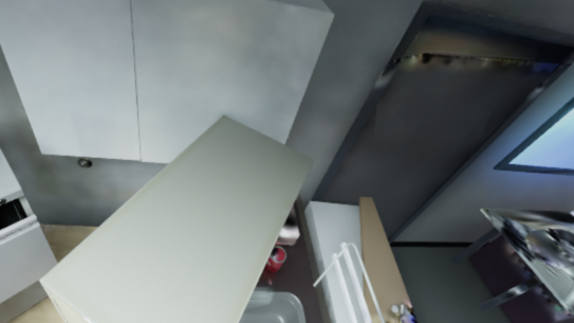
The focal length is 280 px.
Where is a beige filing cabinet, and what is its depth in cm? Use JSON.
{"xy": [170, 271], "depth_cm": 61.7}
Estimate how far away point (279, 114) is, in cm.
112.2
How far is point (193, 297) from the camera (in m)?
0.59
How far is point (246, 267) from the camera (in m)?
0.66
